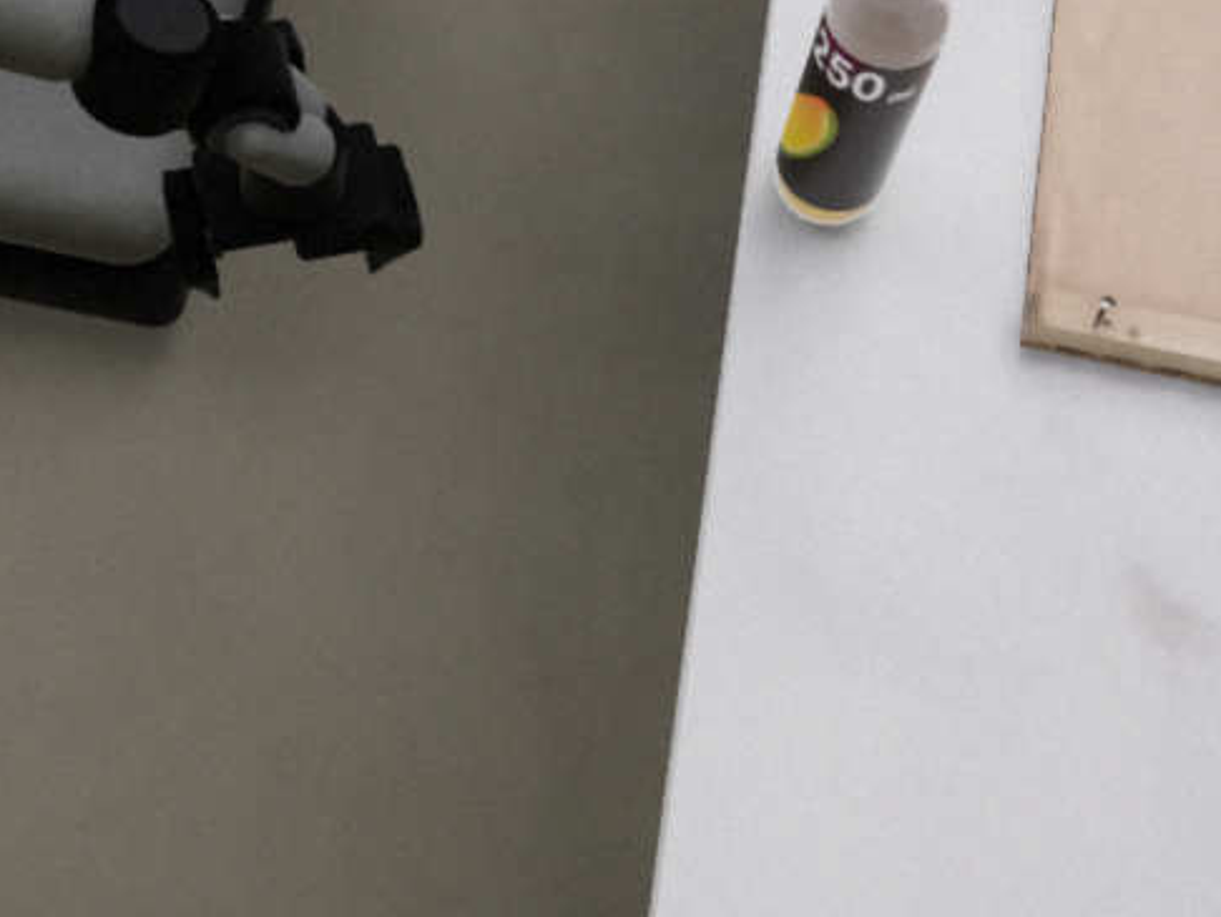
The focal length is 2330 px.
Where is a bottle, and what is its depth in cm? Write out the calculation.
Location: (905, 36)
Edges: (801, 76), (914, 114)
Apparent size = sqrt((914 - 801)**2 + (114 - 76)**2) = 119 px
Physical size ~ 4.9 cm
Distance = focal length * physical size / apparent size = 2330 * 4.9 / 119 = 95.9 cm
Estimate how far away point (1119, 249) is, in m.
1.050
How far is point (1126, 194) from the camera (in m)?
1.064
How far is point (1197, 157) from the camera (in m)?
1.077
